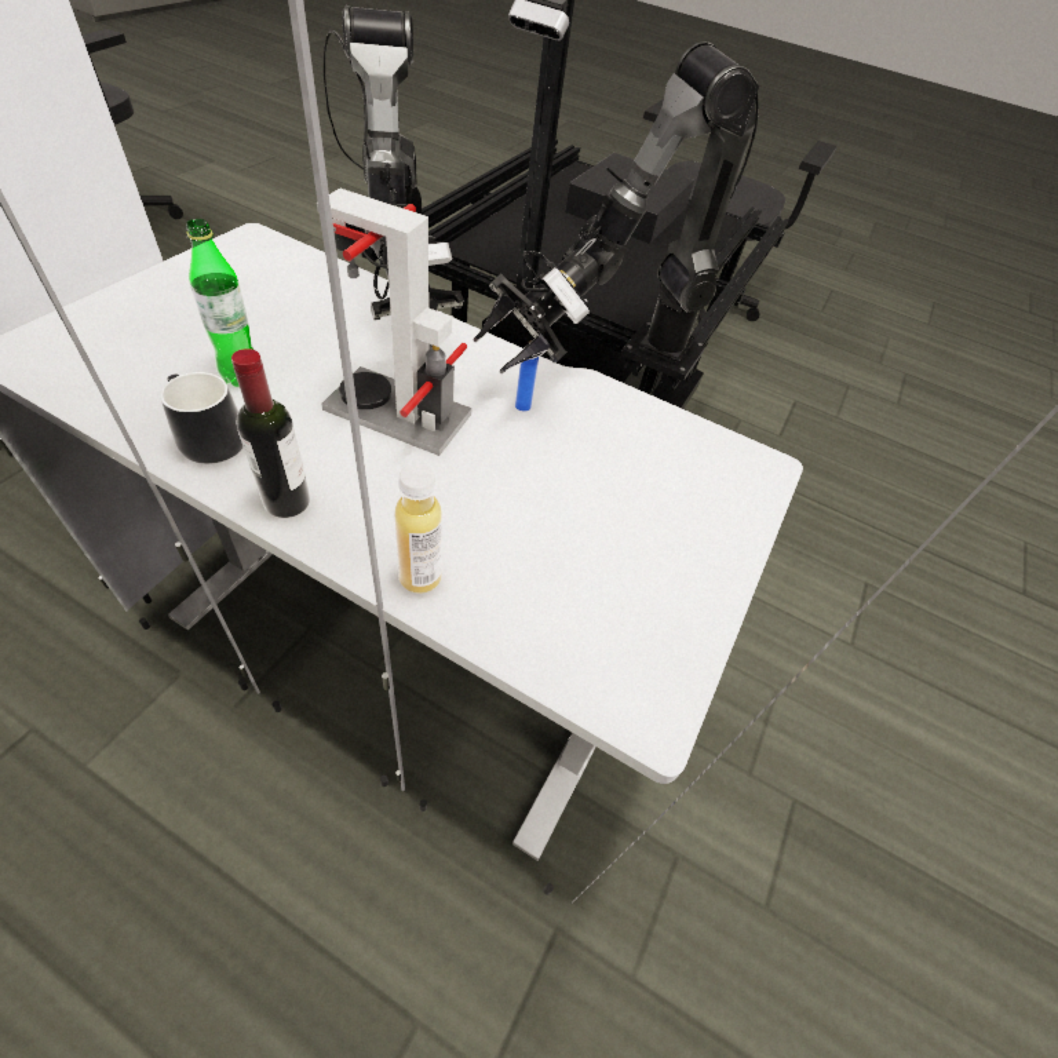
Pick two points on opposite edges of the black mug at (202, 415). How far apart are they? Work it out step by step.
Physical span ≈ 12.5 cm
Edges: (189, 373), (217, 462)
Span in the image = sqrt((217 - 189)^2 + (462 - 373)^2) = 93 px
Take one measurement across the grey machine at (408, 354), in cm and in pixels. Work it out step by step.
Physical span ≈ 32.8 cm
Edges: (388, 203), (421, 449)
Span in the image = sqrt((421 - 388)^2 + (449 - 203)^2) = 248 px
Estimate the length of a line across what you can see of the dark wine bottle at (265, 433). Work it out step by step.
Physical span ≈ 6.3 cm
Edges: (241, 441), (293, 424)
Span in the image = sqrt((293 - 241)^2 + (441 - 424)^2) = 55 px
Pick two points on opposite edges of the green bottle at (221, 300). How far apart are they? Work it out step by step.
Physical span ≈ 6.4 cm
Edges: (197, 308), (242, 294)
Span in the image = sqrt((242 - 197)^2 + (308 - 294)^2) = 47 px
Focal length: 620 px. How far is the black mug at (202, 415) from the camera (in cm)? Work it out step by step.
Depth = focal length * physical span / span in the image = 620 * 12.5 / 93 = 83.3 cm
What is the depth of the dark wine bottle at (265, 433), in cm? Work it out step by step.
Depth = focal length * physical span / span in the image = 620 * 6.3 / 55 = 71.0 cm
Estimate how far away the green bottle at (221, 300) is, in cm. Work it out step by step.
Depth = focal length * physical span / span in the image = 620 * 6.4 / 47 = 84.4 cm
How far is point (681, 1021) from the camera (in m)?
1.15
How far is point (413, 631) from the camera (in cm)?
75.9
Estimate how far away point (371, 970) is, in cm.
114.2
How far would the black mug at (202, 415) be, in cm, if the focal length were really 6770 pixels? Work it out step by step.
Depth = focal length * physical span / span in the image = 6770 * 12.5 / 93 = 909.9 cm
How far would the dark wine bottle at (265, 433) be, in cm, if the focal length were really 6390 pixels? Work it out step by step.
Depth = focal length * physical span / span in the image = 6390 * 6.3 / 55 = 731.9 cm
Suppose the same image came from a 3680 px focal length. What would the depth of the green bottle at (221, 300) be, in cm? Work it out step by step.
Depth = focal length * physical span / span in the image = 3680 * 6.4 / 47 = 501.1 cm
